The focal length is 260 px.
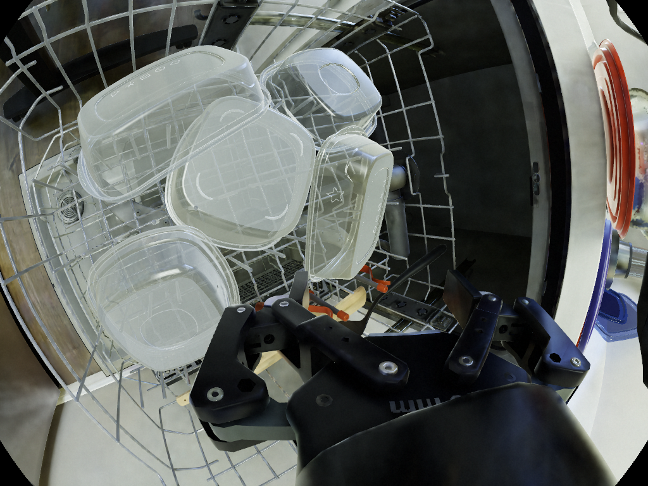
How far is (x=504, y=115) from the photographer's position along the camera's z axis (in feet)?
2.04

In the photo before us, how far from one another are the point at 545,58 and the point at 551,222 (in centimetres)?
20.1

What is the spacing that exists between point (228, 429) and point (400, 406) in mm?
50

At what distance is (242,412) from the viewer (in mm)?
61

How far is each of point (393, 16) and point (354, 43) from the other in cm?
9.3

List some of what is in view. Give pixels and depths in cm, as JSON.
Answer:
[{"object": "clear container", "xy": [339, 214], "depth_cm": 29.2}, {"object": "black utensil", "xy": [420, 264], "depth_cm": 43.4}, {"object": "dish rack", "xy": [405, 178], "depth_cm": 41.1}]

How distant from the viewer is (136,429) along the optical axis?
40.0 centimetres

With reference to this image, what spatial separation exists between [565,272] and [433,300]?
1.098 ft

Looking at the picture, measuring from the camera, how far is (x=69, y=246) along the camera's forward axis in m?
0.43

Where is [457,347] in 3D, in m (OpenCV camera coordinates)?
(0.044, 0.034, 0.074)

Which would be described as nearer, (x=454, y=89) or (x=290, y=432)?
(x=290, y=432)

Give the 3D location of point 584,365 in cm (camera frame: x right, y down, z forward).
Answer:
(9.5, 4.5, 5.4)

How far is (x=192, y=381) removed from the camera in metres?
0.57

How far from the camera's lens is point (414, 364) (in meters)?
0.08

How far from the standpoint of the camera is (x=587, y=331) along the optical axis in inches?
6.77

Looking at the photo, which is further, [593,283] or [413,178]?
[413,178]

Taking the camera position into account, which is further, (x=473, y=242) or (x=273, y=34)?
(x=473, y=242)

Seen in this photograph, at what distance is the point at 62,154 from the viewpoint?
0.18 m
